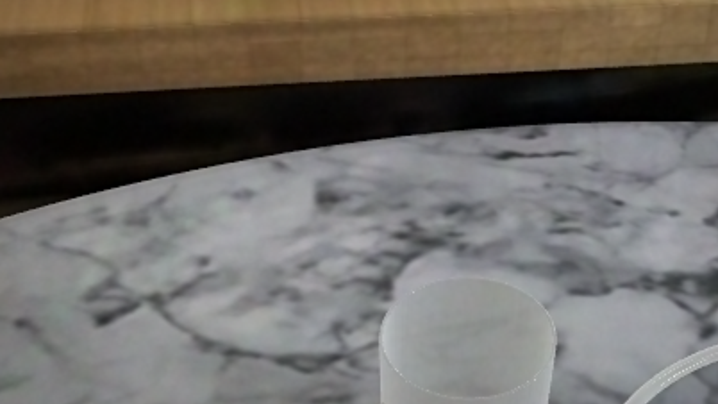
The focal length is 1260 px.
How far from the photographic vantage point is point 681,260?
42.6cm

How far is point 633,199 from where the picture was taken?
45.3 centimetres

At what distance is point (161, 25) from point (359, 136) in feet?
0.31

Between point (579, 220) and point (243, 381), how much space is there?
13.6cm

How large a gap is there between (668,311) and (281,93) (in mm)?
170

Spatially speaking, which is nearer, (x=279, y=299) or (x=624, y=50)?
(x=279, y=299)

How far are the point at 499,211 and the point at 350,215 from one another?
0.173 feet

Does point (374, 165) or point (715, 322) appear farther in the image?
point (374, 165)

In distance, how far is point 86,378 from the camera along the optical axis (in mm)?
386

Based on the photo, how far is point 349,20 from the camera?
45.5cm

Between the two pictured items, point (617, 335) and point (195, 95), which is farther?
point (195, 95)

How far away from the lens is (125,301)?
0.41m

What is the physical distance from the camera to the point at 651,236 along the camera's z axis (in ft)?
1.43

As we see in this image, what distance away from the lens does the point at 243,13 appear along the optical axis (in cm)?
45.6

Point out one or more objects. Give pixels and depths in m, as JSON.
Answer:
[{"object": "clear measuring scoop", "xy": [442, 403], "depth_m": 0.312}]

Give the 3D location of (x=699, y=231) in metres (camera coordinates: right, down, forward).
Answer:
(0.119, 0.010, 0.439)

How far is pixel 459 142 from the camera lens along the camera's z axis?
1.582 ft

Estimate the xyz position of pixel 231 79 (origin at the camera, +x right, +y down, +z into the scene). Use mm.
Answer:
(-47, -45, 465)
